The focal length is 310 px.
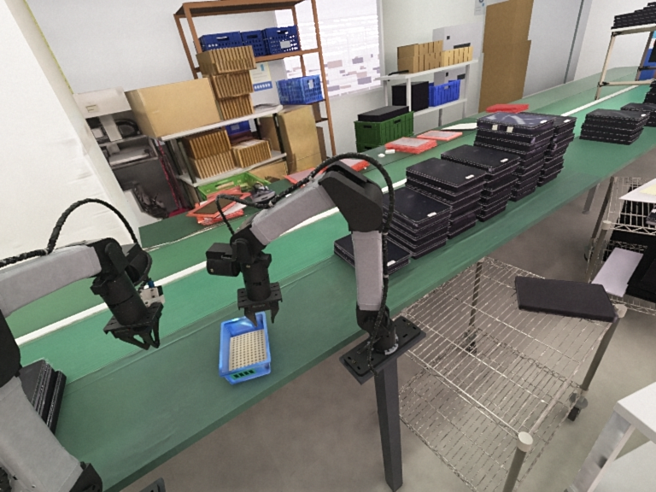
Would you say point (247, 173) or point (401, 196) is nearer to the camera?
point (401, 196)

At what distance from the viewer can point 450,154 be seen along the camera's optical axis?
1.242 meters

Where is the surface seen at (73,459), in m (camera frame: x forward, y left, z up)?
(0.453, 0.375, -0.313)

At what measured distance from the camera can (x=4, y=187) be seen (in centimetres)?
112.3

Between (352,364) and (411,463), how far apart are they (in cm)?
78.8

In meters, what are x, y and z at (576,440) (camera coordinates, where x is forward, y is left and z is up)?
(1.173, -0.947, -0.741)

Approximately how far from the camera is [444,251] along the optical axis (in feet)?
3.573

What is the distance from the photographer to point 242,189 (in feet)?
7.990

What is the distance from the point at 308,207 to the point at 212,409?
1.711 feet

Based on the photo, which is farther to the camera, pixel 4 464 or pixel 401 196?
pixel 401 196

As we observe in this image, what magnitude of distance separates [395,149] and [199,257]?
1547mm

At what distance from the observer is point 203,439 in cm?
138.8

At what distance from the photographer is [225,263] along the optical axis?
0.661m

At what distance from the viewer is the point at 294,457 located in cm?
126.9

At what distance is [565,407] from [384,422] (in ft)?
3.001

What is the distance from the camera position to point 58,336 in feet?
3.230

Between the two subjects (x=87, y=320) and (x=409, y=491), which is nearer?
(x=87, y=320)
